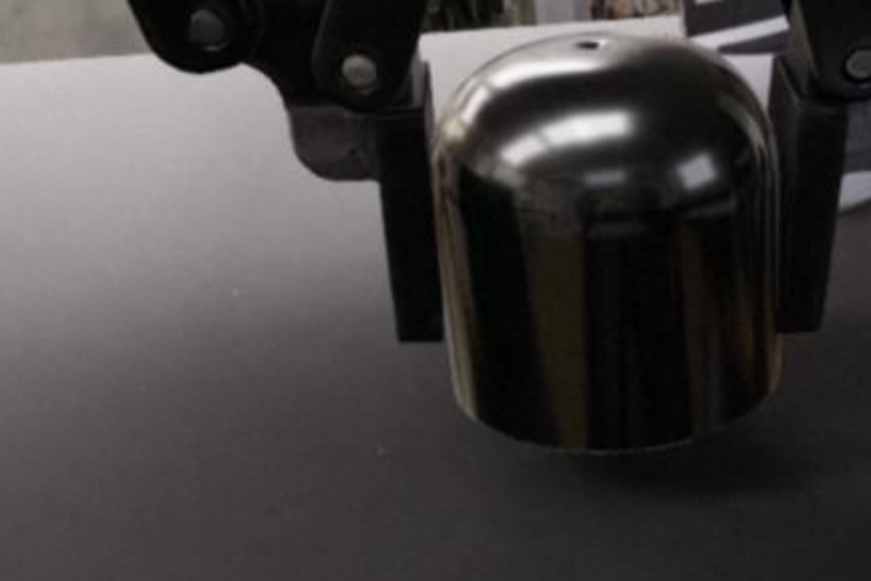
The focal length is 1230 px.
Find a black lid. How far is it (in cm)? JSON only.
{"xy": [620, 161], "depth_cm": 15.9}
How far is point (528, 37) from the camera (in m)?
0.526
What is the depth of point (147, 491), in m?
0.199
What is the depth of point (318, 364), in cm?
23.9
